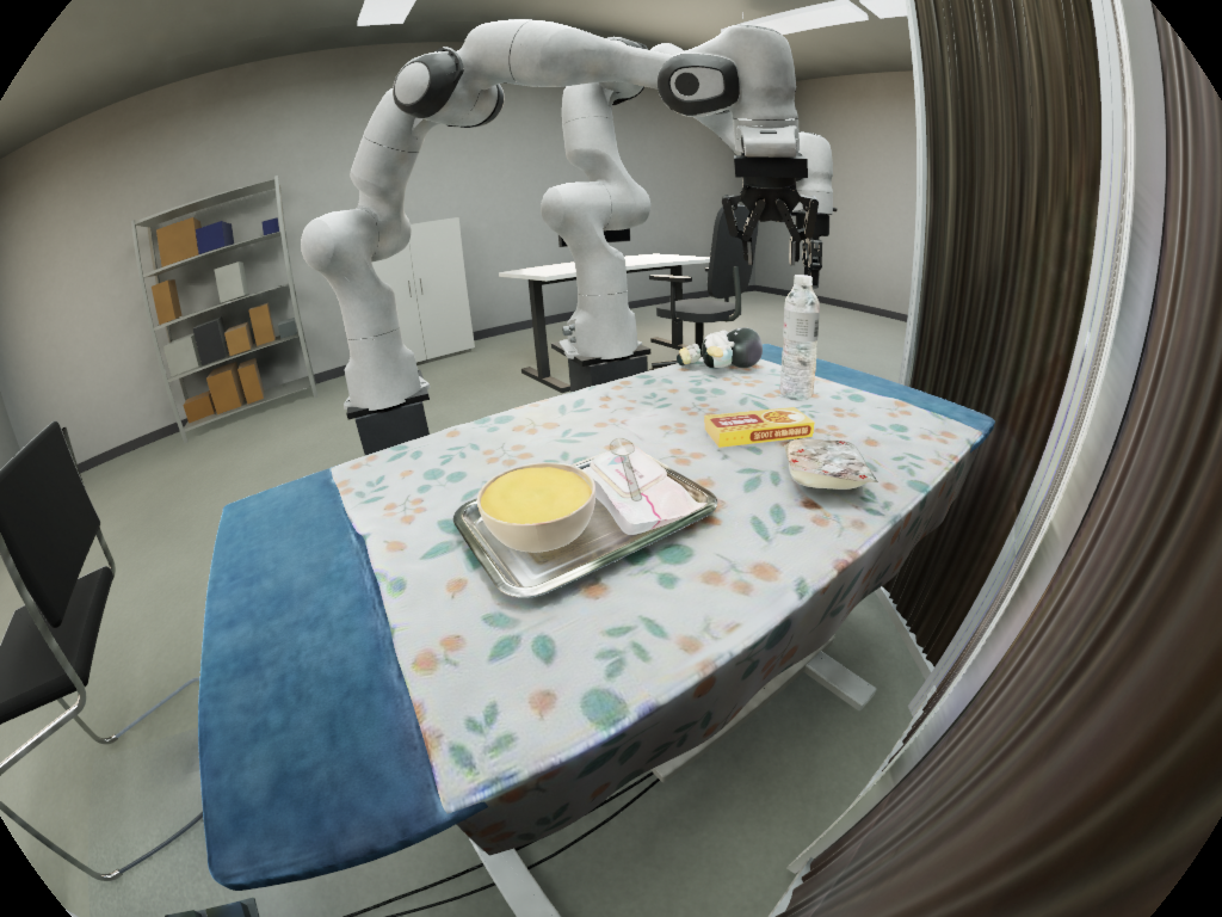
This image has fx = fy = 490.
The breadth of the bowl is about 11.3 centimetres.
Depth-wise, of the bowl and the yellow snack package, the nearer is the bowl.
